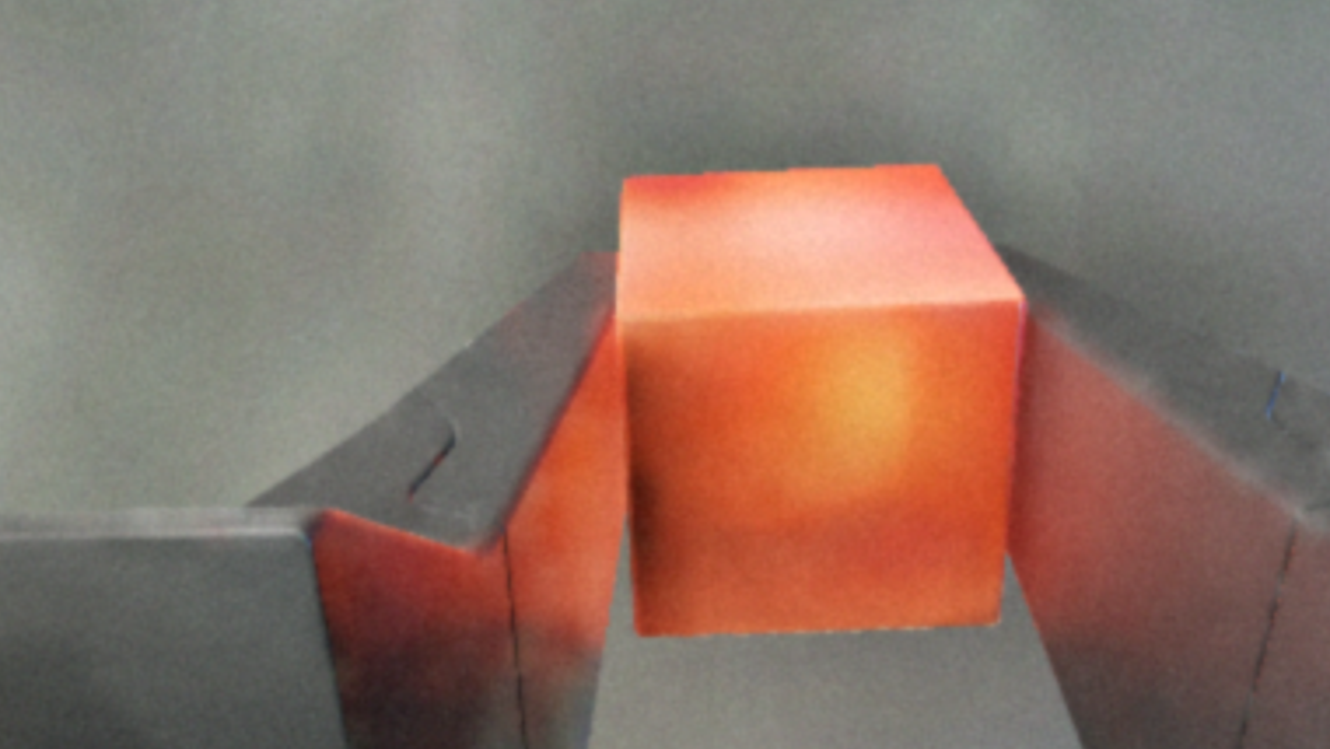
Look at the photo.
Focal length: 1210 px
Q1. How far off is the red block near (845, 365) from whoever took this picture? No need to be exact. Write numbers in words.
A1. Nine centimetres

Q2. Let's figure out how wide the red block near (845, 365) is. No need to be exact. Write numbers in words.
A2. Three centimetres

